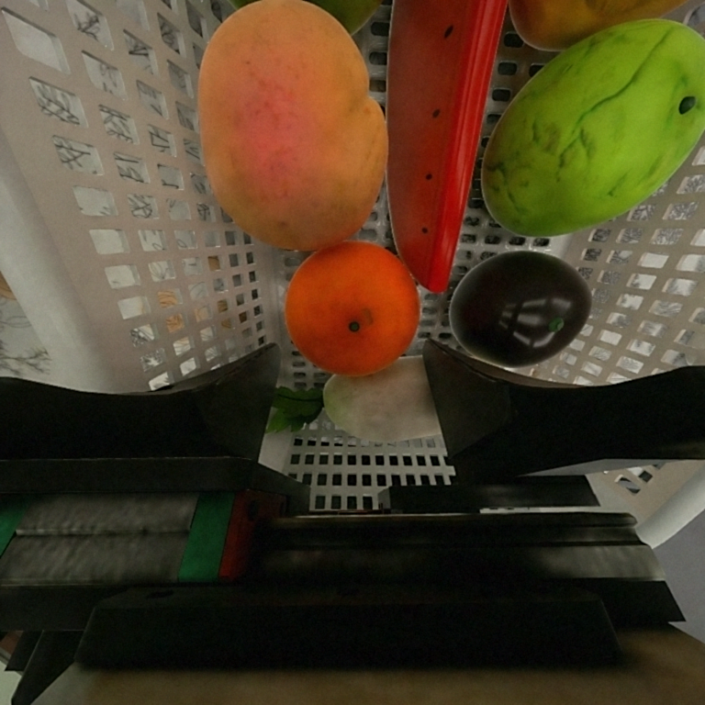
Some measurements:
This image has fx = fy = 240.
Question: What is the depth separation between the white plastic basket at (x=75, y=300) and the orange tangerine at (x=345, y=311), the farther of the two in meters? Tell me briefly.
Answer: 0.044 metres behind.

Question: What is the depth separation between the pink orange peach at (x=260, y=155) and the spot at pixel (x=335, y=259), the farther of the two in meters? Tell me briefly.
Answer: 0.038 metres behind.

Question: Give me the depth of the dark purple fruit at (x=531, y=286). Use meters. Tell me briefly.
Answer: Approximately 0.109 metres.

